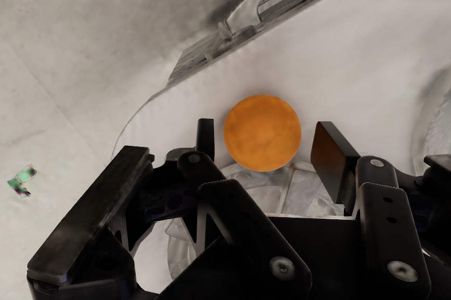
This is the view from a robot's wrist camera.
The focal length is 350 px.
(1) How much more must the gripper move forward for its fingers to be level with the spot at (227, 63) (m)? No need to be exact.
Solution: Around 0.04 metres forward.
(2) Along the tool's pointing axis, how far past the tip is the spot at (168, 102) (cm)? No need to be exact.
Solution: 4 centimetres from the fingertips.
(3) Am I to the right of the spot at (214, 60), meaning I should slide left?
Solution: Yes.
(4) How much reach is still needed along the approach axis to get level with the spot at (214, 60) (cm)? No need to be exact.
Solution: About 4 centimetres along the axis.
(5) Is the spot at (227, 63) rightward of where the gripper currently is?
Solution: No.
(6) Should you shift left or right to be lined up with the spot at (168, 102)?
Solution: My answer: left.
